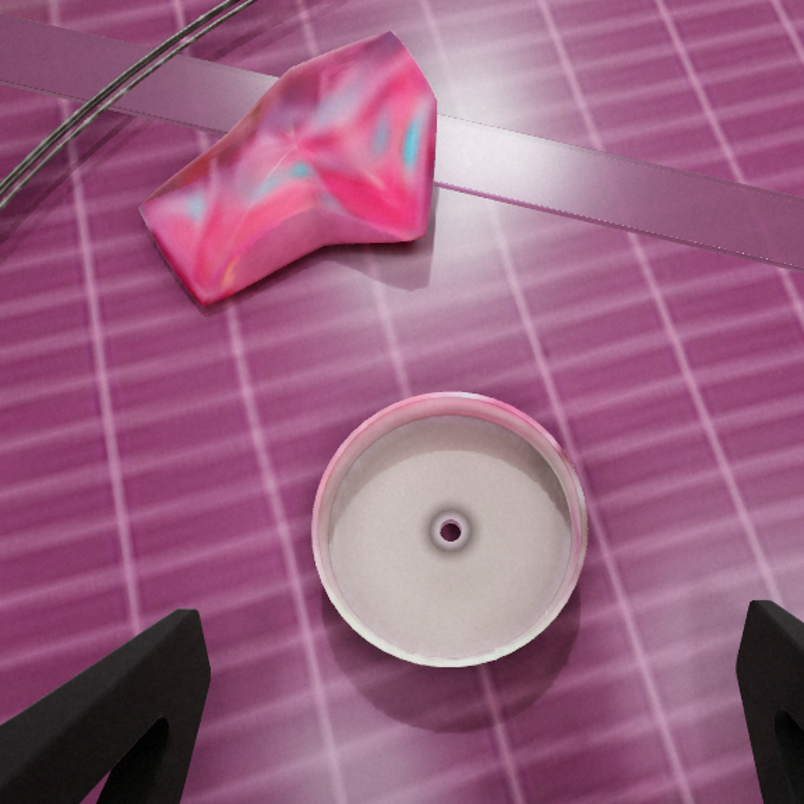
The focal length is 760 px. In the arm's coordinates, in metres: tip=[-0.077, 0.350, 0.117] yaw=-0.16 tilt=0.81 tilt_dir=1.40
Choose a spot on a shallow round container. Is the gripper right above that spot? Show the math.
Shallow round container: pixel (489, 479)
Spot straight below the gripper: (472, 643)
Error right in the picture: about 0.003 m
Error up in the picture: about 0.032 m
Picture right, in the arm's axes = (cos(yaw), sin(yaw)) = (cos(-0.16), sin(-0.16)) = (0.987, -0.159)
Picture up, in the arm's axes = (-sin(yaw), cos(yaw)) = (0.159, 0.987)
Move = error right * picture right + error up * picture up = 0.003 * (0.987, -0.159) + 0.032 * (0.159, 0.987) = (0.008, 0.031) m
New position = tip + move = (-0.077, 0.350) + (0.008, 0.031) = (-0.069, 0.381) m
Distance to move = sqrt(0.008^2 + 0.031^2) = 0.032 m
Lined up (within 0.02 m)? 0.032 >= 0.02, so no
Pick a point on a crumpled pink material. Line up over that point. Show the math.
Crumpled pink material: pixel (363, 133)
Spot straight below the gripper: (472, 643)
Error right in the picture: about -0.026 m
Error up in the picture: about 0.108 m
Picture right, in the arm's axes = (cos(yaw), sin(yaw)) = (cos(-0.16), sin(-0.16)) = (0.987, -0.159)
Picture up, in the arm's axes = (-sin(yaw), cos(yaw)) = (0.159, 0.987)
Move = error right * picture right + error up * picture up = -0.026 * (0.987, -0.159) + 0.108 * (0.159, 0.987) = (-0.008, 0.111) m
New position = tip + move = (-0.077, 0.350) + (-0.008, 0.111) = (-0.085, 0.461) m
Distance to move = sqrt((-0.008)^2 + 0.111^2) = 0.111 m
Lined up before moving (within 0.02 m)? 0.111 >= 0.02, so no
